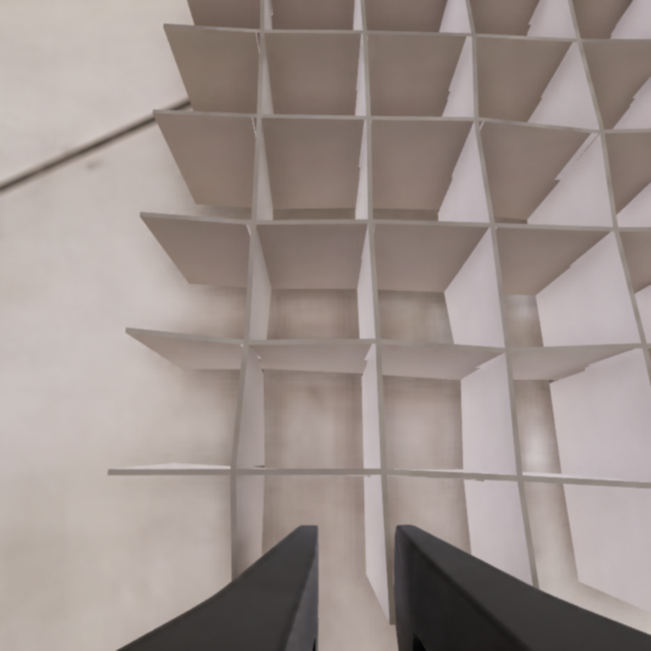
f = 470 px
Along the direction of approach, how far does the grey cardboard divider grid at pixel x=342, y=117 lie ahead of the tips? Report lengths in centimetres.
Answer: 2.0cm or so.
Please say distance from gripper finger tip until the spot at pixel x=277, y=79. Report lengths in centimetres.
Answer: roughly 9.3cm
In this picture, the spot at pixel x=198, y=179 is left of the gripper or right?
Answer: That's left.
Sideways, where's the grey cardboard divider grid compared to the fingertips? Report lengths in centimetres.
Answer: 0.2cm to the left, more or less.
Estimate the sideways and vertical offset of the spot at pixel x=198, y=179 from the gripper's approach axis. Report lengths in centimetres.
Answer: Move the gripper 3.2cm to the left and 6.3cm up.
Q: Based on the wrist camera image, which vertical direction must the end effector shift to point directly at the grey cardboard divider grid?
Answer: In the picture, up.
